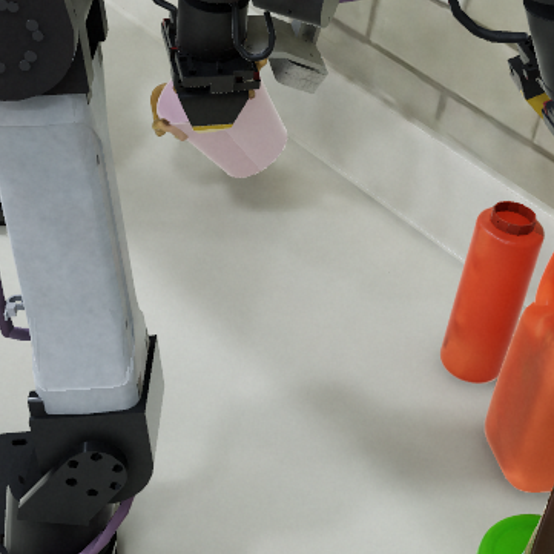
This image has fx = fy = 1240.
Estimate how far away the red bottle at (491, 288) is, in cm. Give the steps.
Physical size ≈ 15.2 cm
Opposite edges: (464, 380), (518, 202)
Size in the image = sqrt((518 - 464)^2 + (380 - 202)^2) = 186 px
Depth = focal length * physical size / size in the image = 1240 * 15.2 / 186 = 101.3 cm
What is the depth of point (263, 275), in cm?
106.6
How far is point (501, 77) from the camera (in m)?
1.08
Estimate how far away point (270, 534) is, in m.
0.82
